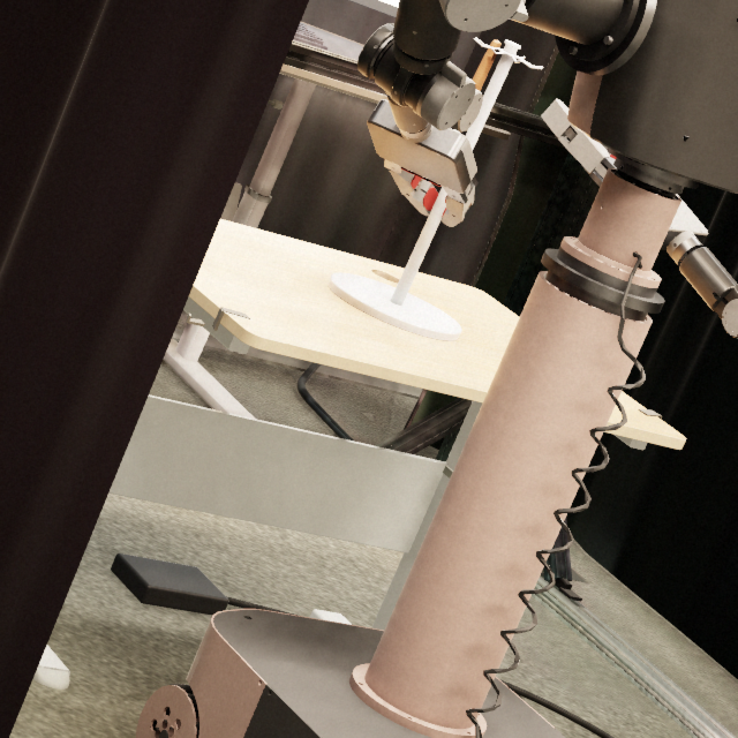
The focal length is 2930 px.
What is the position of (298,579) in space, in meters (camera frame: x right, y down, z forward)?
(-0.121, 0.359, 5.003)

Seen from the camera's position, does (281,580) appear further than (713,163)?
Yes

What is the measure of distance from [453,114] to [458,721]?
0.786 metres

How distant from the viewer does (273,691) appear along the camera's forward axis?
3693mm

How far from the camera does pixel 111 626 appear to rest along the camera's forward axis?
14.487 ft

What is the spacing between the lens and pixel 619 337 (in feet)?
11.921

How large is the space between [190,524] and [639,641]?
94.7 centimetres

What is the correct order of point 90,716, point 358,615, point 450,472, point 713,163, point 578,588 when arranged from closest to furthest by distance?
point 713,163
point 90,716
point 450,472
point 358,615
point 578,588

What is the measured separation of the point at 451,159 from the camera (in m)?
4.026

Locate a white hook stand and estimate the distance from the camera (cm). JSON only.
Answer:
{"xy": [367, 295], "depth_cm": 427.8}

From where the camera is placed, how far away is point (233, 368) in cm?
619.8

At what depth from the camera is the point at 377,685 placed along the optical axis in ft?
12.465

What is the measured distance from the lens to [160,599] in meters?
4.579

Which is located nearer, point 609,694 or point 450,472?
point 450,472

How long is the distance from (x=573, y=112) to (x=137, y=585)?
1.298 m

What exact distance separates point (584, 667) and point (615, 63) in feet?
6.242

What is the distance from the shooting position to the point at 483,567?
3.727 meters

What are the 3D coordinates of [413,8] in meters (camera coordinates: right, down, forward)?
(0.053, -0.432, 3.520)
